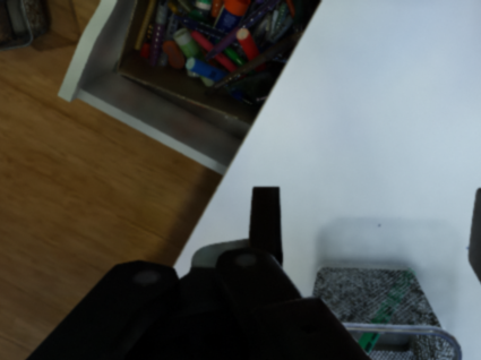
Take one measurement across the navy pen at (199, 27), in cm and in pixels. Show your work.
True size ~ 6.2 cm
Edge pixels: (173, 16), (222, 38)
Size in the image = sqrt((222 - 173)**2 + (38 - 16)**2) = 54 px
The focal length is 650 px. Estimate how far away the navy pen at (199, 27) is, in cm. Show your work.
Depth = focal length * true size / size in the image = 650 * 6.2 / 54 = 74.6 cm
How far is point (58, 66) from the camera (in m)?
1.223
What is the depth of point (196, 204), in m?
1.285
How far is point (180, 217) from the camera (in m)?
1.300
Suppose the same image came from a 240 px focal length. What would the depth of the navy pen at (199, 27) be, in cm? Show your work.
Depth = focal length * true size / size in the image = 240 * 6.2 / 54 = 27.6 cm
